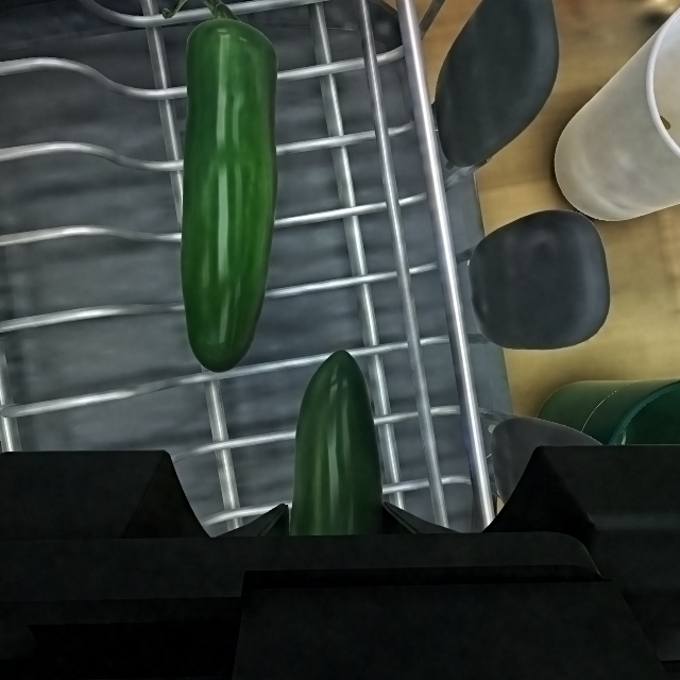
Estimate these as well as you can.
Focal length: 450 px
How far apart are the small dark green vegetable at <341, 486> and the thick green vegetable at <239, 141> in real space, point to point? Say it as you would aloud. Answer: Twelve centimetres.
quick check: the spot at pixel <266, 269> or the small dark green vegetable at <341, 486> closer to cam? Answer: The small dark green vegetable at <341, 486>.
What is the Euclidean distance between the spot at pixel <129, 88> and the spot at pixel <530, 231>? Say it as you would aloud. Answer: Seventeen centimetres.
